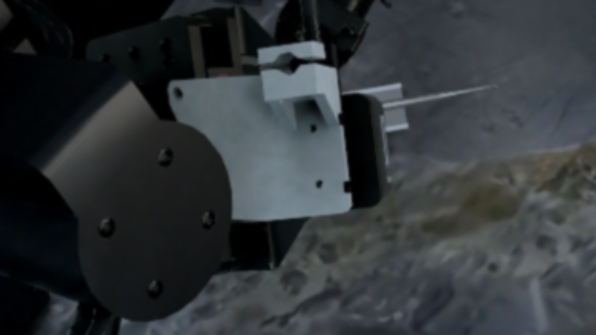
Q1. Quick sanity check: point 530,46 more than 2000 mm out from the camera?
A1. no

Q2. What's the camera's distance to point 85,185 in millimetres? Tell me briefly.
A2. It's roughly 242 mm from the lens.

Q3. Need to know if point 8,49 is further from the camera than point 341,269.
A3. no

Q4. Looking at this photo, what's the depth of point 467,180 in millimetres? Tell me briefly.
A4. Looks like 852 mm.

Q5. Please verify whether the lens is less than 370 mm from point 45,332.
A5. no

